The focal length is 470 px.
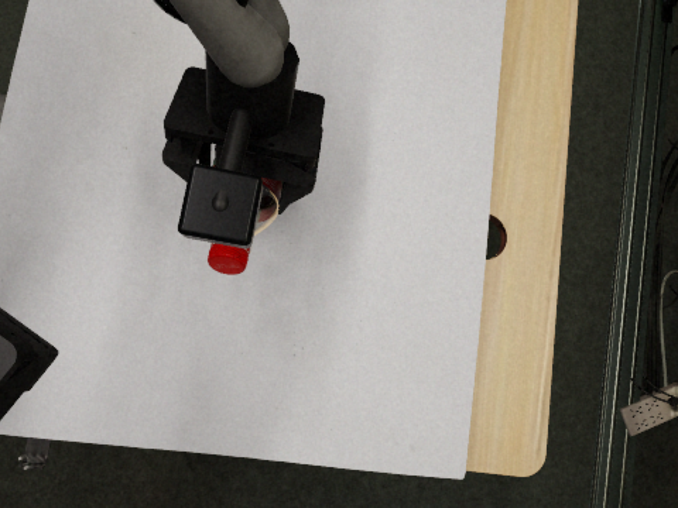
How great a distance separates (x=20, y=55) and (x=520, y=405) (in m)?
0.622

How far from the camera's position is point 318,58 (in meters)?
0.502

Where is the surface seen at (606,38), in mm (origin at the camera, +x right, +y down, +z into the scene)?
(754, -607, 1352)

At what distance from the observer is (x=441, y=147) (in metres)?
0.510

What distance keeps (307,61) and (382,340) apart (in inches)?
11.90

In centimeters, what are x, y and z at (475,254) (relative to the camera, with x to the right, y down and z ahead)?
(14.3, 0.1, 50.1)

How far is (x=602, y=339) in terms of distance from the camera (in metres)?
1.241

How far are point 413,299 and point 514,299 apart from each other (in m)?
0.123

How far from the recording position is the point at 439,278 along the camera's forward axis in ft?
1.616

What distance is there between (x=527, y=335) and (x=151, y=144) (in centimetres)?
44.2

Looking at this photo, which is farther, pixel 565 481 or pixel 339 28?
pixel 565 481

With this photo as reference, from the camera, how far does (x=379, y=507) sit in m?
1.110

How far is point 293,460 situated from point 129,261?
0.247 meters

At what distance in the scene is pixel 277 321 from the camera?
0.464m

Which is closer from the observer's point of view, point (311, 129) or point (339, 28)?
point (311, 129)

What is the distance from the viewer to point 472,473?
3.776 ft

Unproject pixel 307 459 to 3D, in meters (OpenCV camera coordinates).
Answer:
(-0.030, 0.197, 0.452)

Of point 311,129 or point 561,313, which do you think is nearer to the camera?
point 311,129

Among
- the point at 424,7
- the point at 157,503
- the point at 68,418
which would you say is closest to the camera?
the point at 68,418

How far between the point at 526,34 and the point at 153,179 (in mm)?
457

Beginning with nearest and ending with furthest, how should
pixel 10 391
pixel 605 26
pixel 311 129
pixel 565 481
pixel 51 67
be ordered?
pixel 10 391
pixel 311 129
pixel 51 67
pixel 565 481
pixel 605 26

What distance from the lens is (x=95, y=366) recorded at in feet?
1.426

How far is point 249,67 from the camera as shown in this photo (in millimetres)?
261
